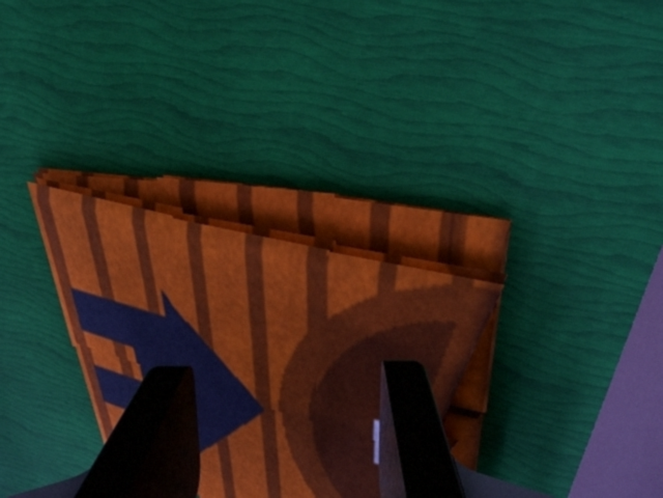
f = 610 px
The distance between the lens and the spot at (509,394) is twenty-five centimetres.
The spot at (523,409) is at a depth of twenty-five centimetres.
The camera sees the spot at (539,108) at a depth of nineteen centimetres.
As far as I can tell, the spot at (377,294) is twenty-two centimetres from the camera.
The distance between the lens and the spot at (253,208) is twenty-four centimetres.
The spot at (581,313) has a depth from the camera of twenty-two centimetres.
